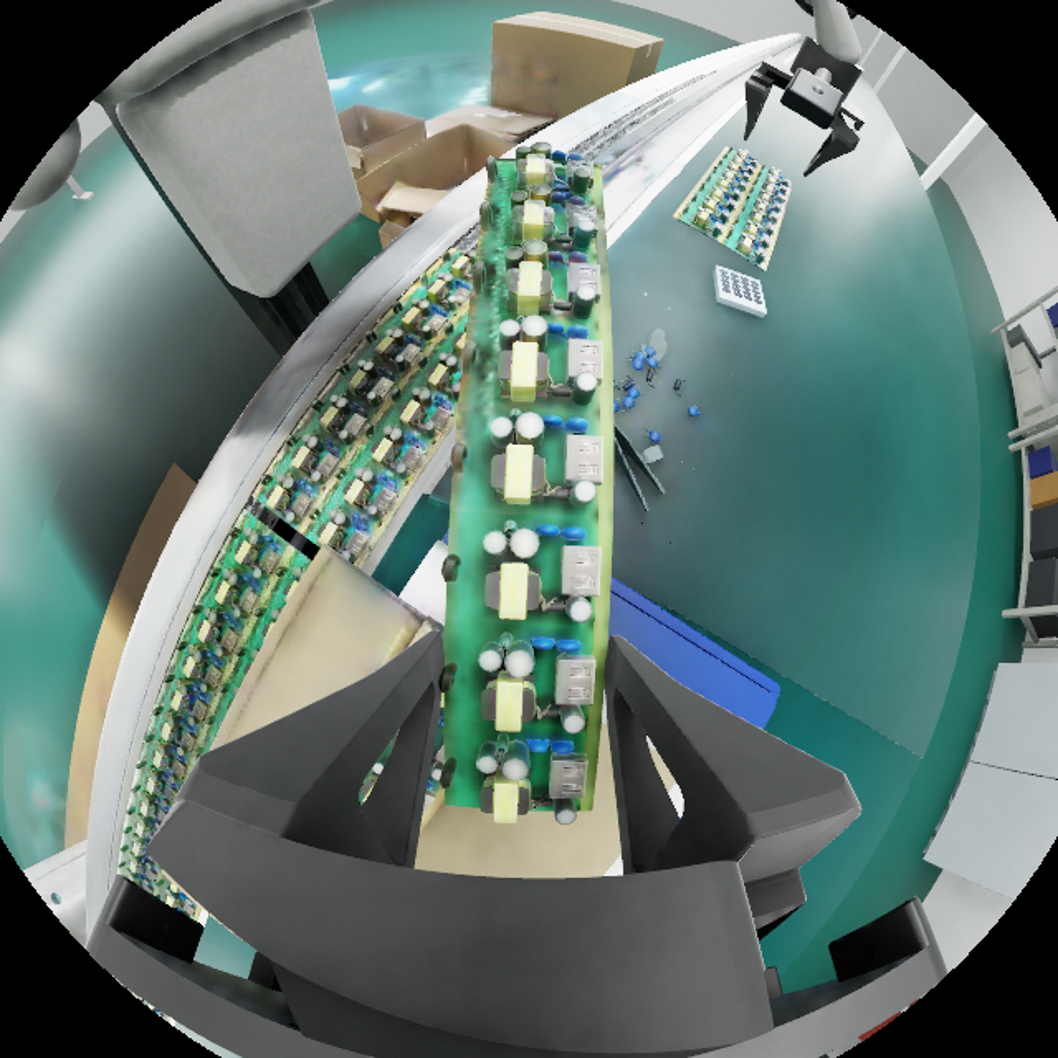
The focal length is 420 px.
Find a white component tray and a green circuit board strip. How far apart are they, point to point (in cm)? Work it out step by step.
White component tray: pixel (741, 295), depth ≈ 27.4 cm
Green circuit board strip: pixel (559, 386), depth ≈ 11.6 cm
Gap across the image ≈ 22.0 cm
Depth gap = 27.4 − 11.6 = 15.8 cm
Total distance = √(gap across the image² + depth gap²) = √(22.0² + 15.8²) = 27.1 cm
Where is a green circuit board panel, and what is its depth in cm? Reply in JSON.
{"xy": [761, 202], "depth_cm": 30.1}
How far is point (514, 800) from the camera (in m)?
0.100
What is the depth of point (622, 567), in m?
0.237
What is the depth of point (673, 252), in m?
0.287
